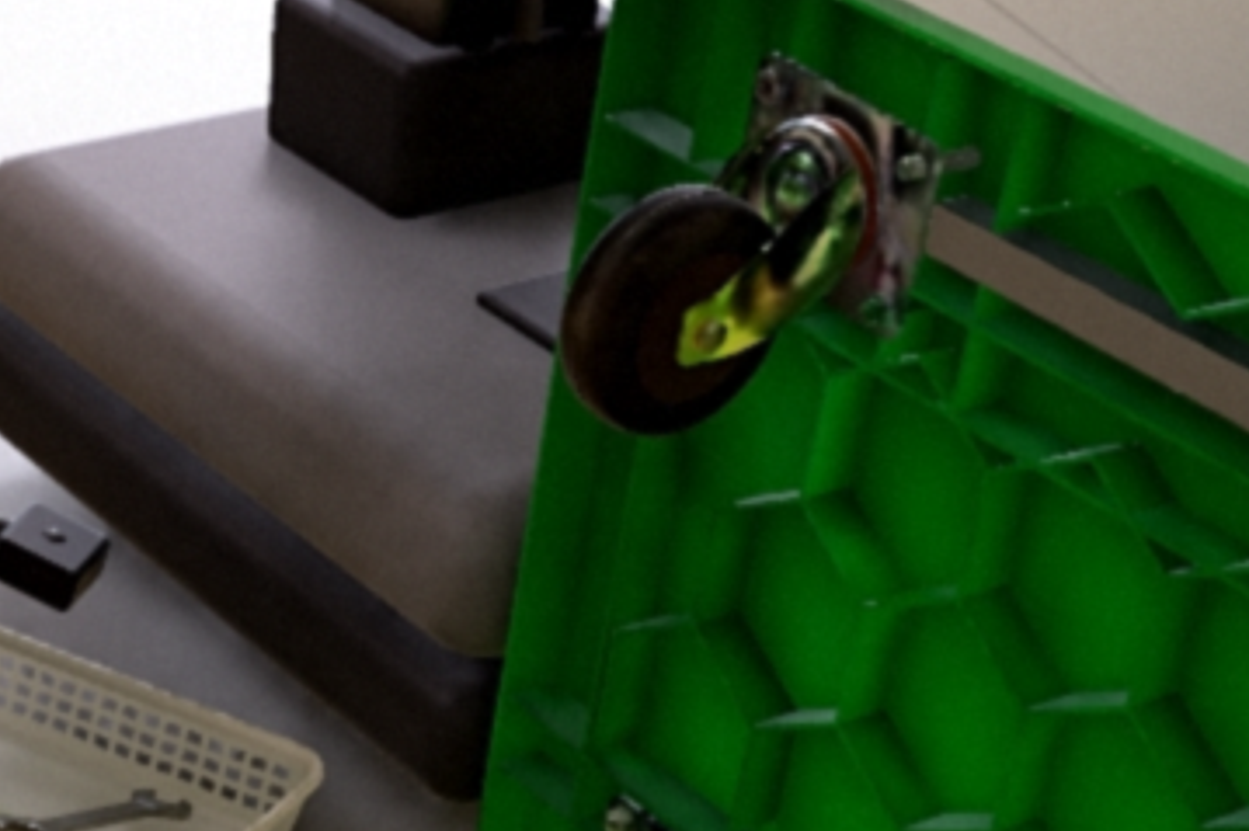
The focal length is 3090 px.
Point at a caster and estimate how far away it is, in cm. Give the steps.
Pixel: (673, 328)
Opposite edges: (618, 427), (900, 121)
Size in the image = √((900 - 618)² + (427 - 121)²) = 416 px
Real size ≈ 14.9 cm
Depth = focal length × real size / size in the image = 3090 × 14.9 / 416 = 110.7 cm
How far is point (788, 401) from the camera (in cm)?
123.5
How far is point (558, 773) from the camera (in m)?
1.401
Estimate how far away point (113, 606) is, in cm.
164.6
